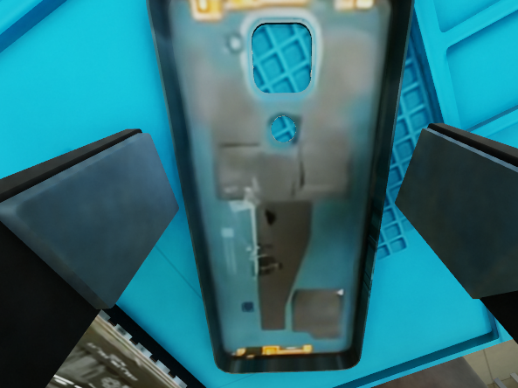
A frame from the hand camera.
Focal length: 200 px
1. Quick check: fingertips to the spot at [31, 0], along the approach axis, how far? No need to be exact.
2 cm
2. Identify whether the spot at [31, 0] is left or right of the gripper in the image.
(A) left
(B) right
A
